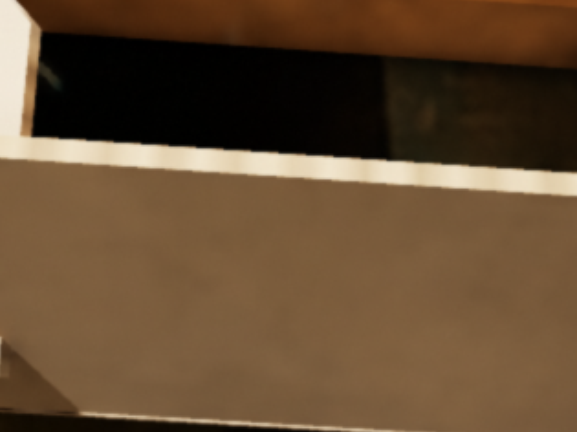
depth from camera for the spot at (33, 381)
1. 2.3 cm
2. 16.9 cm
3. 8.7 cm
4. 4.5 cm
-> 2.
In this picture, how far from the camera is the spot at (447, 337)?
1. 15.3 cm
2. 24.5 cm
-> 1.
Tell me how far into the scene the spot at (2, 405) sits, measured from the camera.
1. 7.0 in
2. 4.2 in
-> 1.
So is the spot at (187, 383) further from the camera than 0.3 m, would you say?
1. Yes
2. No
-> 2.
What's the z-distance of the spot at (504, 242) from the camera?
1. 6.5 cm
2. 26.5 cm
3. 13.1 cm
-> 3.
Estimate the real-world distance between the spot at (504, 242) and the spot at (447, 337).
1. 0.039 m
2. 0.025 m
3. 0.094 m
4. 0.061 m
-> 2.
